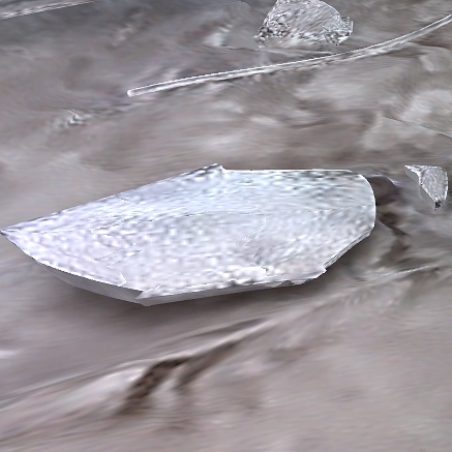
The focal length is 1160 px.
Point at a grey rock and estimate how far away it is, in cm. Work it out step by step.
Location: (189, 254)
Edge pixels: (29, 256), (375, 207)
Size in pixels = √((375 - 29)² + (256 - 207)²) = 349 px
Physical size ≈ 18.2 cm
Depth = focal length · physical size / size in pixels = 1160 · 18.2 / 349 = 60.5 cm
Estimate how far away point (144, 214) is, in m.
0.61
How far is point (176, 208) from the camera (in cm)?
61.1
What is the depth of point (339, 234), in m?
0.61
